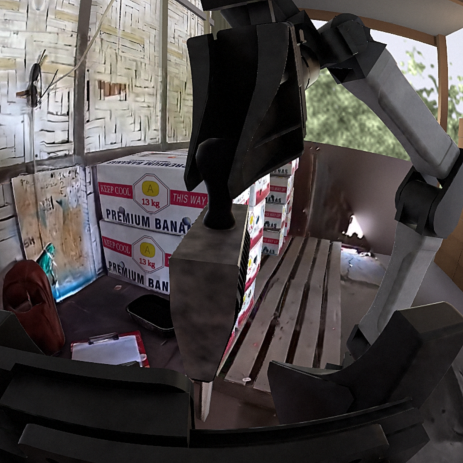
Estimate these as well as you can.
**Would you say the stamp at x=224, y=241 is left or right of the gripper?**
right

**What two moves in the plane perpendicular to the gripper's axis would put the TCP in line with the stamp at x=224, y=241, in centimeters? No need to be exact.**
right: 1 cm, then up: 6 cm

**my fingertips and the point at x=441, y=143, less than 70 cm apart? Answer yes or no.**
yes

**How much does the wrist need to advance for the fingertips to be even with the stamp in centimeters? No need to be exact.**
about 5 cm

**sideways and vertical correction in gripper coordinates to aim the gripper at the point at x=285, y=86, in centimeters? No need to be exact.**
right: 6 cm, then up: 16 cm

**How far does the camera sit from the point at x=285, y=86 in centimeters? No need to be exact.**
about 17 cm

